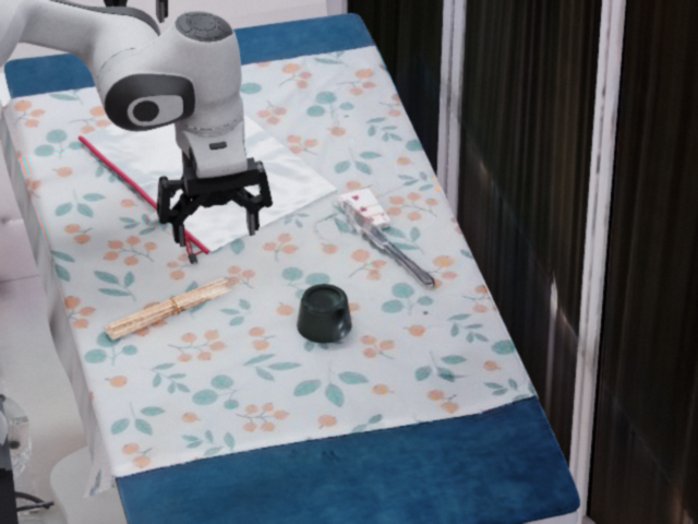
So how far away from us is the dark cup at (321, 316) in this picture? (in m) Leave out the unit. -> 3.91
If you measured straight from the knife at (428, 280) to the dark cup at (321, 316) with a ruler, what would you get? (in m) Leave out the unit. -> 0.19
Is pixel (646, 212) at less than 10 m from the camera? (yes/no) -> yes
How far is pixel (553, 44) to pixel (274, 493)? (in m) Leave out the unit. -> 0.91
Could you estimate how far pixel (213, 314) is from the camera? (in m) Leave out the unit. -> 3.98
